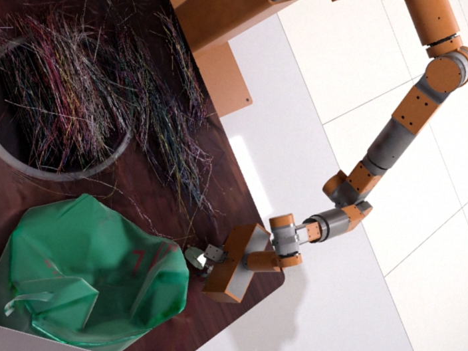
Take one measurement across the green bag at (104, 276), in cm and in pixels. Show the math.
Actual size: about 32.2 cm
Opposite edges: (4, 249), (185, 298)
Size in pixels = sqrt((185 - 4)^2 + (298 - 249)^2) = 188 px
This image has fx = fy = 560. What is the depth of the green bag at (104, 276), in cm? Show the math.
Distance = focal length * actual size / size in pixels = 560 * 32.2 / 188 = 95.9 cm
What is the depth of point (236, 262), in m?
1.12
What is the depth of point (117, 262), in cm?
110.4
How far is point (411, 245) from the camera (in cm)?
289.2
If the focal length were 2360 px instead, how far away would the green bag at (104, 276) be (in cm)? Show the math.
Distance = focal length * actual size / size in pixels = 2360 * 32.2 / 188 = 404.2 cm
